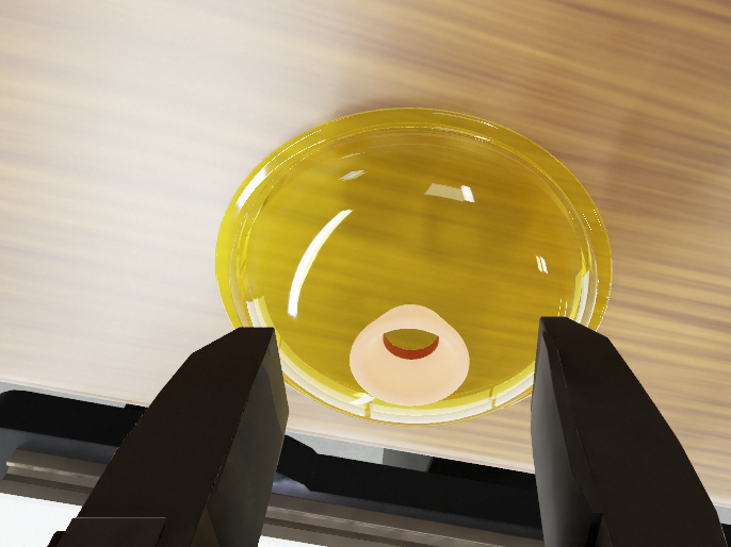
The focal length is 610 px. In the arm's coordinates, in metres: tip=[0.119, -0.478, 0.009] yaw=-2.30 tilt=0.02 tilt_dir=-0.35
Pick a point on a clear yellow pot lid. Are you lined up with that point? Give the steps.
Clear yellow pot lid: at (468, 263)
Going straight down, the gripper lands at: (409, 317)
Offset right in the image ≈ 0.012 m
Offset up in the image ≈ 0.013 m
Image right, in the arm's axes = (cos(yaw), sin(yaw)) = (cos(-2.30), sin(-2.30)) = (-0.666, -0.746)
Image up, in the arm's axes = (-sin(yaw), cos(yaw)) = (0.746, -0.666)
Move = offset right × image right + offset up × image up = 0.012 × (-0.666, -0.746) + 0.013 × (0.746, -0.666) = (0.002, -0.018) m
Target = tip + move = (0.119, -0.478) + (0.002, -0.018) = (0.121, -0.496) m
Distance to move = √(0.002² + (-0.018)²) = 0.018 m
Lined up (within 0.02 m)? 0.018 < 0.02, so yes
